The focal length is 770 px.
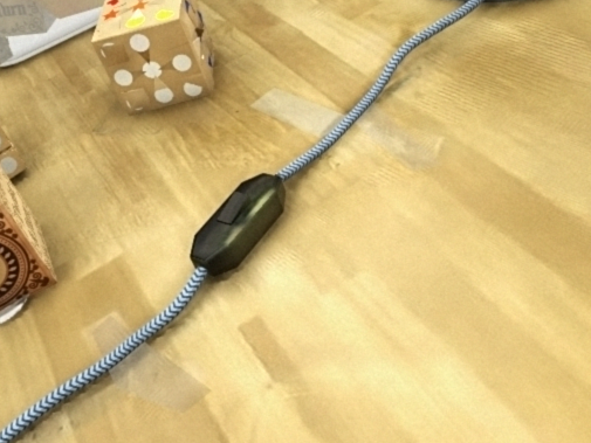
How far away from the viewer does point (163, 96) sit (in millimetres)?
474

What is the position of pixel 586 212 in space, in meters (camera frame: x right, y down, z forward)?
(0.120, -0.004, 0.326)

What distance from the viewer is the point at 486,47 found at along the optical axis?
0.432 m

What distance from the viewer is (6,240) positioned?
0.357 m

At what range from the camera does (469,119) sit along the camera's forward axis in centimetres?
39.0

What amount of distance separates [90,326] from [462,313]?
0.169 m

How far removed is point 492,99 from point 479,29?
0.069m

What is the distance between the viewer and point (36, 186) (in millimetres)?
456

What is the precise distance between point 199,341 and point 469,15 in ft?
0.850

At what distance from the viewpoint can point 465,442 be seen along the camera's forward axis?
266mm

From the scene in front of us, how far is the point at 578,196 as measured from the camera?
0.334 meters

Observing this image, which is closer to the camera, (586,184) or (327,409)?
(327,409)

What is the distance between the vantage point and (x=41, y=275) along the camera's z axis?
1.237 feet

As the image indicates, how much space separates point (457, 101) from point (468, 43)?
0.053m

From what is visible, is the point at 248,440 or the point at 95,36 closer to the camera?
the point at 248,440

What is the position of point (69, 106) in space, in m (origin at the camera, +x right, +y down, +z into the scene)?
(-0.154, -0.078, 0.517)

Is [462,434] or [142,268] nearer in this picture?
[462,434]
